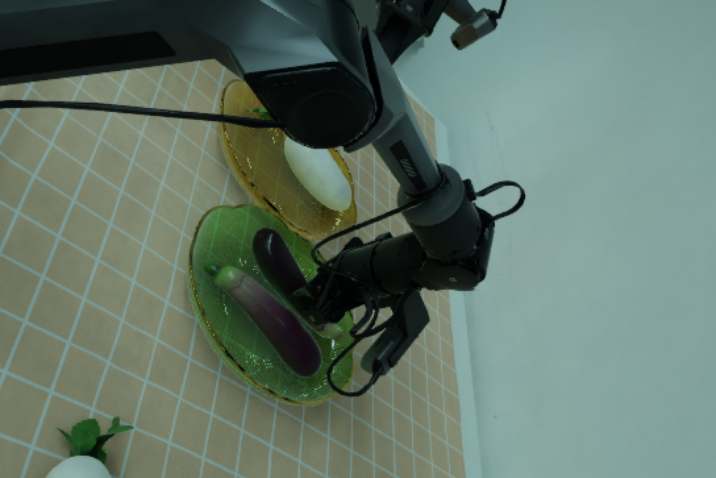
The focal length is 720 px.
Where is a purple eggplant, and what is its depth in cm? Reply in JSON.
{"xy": [255, 300], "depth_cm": 77.9}
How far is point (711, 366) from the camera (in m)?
0.906
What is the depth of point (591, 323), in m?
1.068
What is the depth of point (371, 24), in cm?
222.0
